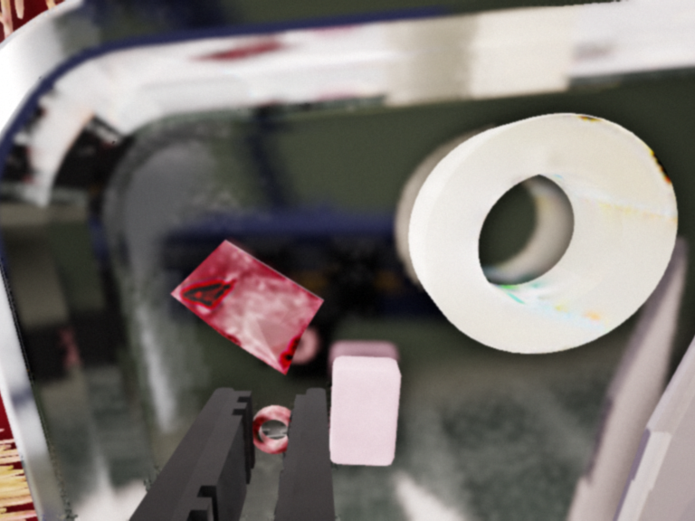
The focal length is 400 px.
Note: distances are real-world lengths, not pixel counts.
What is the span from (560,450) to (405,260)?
67 millimetres

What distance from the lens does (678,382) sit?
9.5 centimetres

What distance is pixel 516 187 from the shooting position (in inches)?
3.63

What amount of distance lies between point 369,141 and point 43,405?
0.092 m

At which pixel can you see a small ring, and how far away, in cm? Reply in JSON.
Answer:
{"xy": [276, 412], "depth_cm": 7.8}

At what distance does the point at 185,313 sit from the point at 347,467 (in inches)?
2.30

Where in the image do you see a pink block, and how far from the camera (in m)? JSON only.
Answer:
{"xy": [374, 416], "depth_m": 0.095}

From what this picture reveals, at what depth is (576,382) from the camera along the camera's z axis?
10.3cm

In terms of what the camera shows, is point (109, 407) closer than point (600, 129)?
No

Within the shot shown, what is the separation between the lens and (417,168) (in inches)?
3.57

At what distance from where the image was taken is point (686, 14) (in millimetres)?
75

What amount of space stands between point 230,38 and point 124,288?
61 mm

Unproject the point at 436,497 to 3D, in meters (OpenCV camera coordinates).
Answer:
(0.024, 0.065, 0.110)

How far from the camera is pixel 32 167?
0.078 m

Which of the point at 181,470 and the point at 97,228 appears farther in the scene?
the point at 97,228

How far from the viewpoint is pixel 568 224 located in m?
0.094

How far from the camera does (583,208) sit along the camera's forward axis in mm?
89

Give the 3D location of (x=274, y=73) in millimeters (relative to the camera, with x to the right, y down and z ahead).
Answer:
(-14, -37, 79)
